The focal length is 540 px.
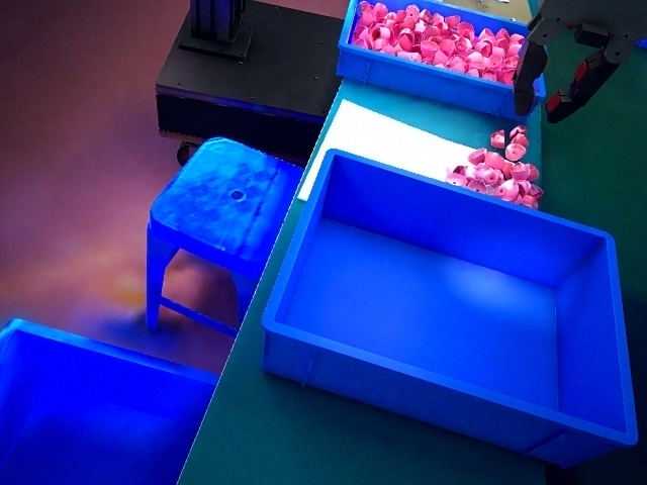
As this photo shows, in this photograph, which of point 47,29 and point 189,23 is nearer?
point 189,23

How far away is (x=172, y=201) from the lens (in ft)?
3.759

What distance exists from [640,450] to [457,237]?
370 millimetres

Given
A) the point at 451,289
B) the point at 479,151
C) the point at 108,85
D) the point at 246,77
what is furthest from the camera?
the point at 108,85

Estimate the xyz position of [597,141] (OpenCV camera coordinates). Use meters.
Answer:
(0.572, -0.210, 1.125)

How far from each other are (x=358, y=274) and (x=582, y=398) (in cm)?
32.6

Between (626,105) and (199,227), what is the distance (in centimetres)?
99.3

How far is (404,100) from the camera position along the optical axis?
1.055 meters

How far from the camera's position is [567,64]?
4.251 feet

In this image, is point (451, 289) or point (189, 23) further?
point (189, 23)

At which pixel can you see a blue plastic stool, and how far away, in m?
[211, 180], 1.201 m

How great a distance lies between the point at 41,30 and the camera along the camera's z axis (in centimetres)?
212.6

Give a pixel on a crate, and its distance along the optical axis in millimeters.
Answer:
(514, 304), 794 millimeters

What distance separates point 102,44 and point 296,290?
1835 millimetres

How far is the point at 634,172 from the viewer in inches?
42.65

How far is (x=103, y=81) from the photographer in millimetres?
2010

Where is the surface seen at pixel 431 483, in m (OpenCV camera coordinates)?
(0.124, 0.278, 0.621)

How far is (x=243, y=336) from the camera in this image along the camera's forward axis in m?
0.692

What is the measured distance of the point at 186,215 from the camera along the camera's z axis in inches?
44.47
